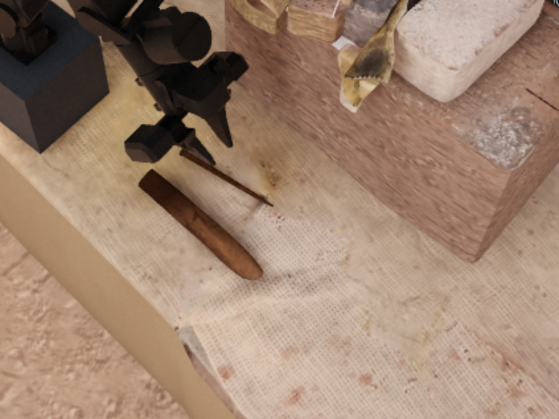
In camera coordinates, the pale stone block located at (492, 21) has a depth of one hundred thirty-six centimetres.
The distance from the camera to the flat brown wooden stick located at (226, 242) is one hundred fifty-six centimetres.
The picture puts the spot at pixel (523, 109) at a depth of one hundred thirty-nine centimetres.
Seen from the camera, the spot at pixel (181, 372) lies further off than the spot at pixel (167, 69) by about thirty-one centimetres.
